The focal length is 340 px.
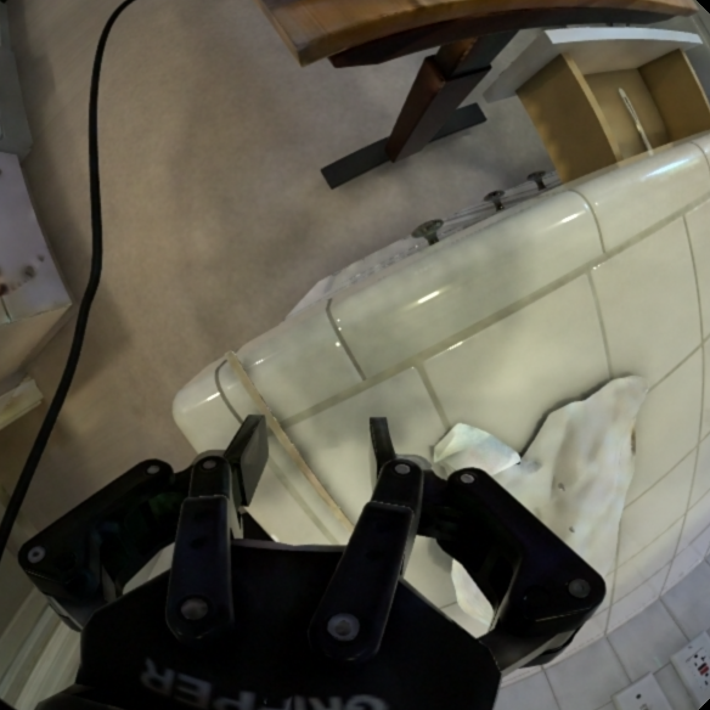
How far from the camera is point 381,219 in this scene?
101.5cm

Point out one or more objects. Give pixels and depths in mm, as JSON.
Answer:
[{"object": "thin wooden stick", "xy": [316, 486], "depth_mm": 182}, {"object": "drawer", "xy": [581, 99], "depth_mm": 209}]

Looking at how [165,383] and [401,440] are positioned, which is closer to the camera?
[401,440]

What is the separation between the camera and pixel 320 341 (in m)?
0.16

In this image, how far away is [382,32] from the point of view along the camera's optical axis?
18.0 cm

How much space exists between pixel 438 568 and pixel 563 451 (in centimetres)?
12.3

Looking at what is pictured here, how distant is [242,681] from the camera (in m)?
0.04

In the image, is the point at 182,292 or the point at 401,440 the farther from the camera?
the point at 182,292

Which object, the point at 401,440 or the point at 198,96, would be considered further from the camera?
the point at 198,96

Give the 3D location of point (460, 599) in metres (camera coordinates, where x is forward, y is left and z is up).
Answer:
(0.164, -0.064, -0.147)

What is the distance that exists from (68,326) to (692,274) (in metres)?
1.67

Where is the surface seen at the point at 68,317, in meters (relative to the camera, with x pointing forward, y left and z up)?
(1.030, 1.136, 0.149)

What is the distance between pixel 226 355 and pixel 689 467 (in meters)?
0.41

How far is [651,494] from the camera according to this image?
0.697 ft

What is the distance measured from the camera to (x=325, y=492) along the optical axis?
7.23 inches

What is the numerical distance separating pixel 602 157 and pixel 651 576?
0.51m

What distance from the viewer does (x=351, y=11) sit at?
157 millimetres

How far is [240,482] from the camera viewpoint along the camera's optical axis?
10.8 cm
